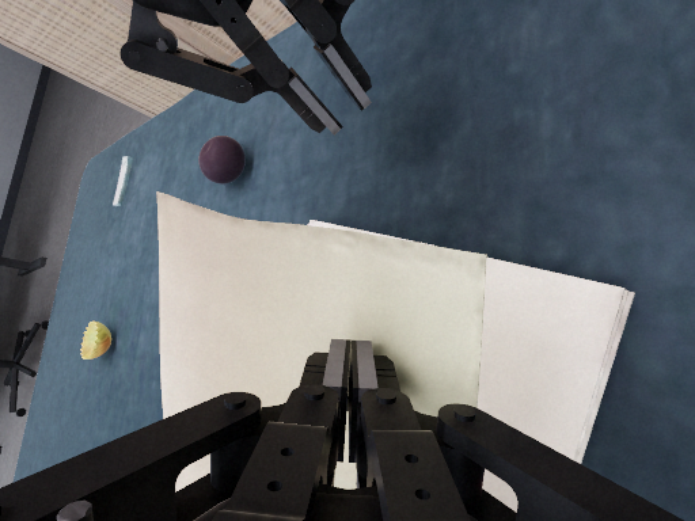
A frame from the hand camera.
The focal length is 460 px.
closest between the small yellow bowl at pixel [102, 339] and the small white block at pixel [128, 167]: The small yellow bowl.
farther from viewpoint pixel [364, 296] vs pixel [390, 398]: Pixel [364, 296].
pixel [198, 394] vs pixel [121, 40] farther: Pixel [121, 40].
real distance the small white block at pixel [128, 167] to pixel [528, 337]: 0.639 m.
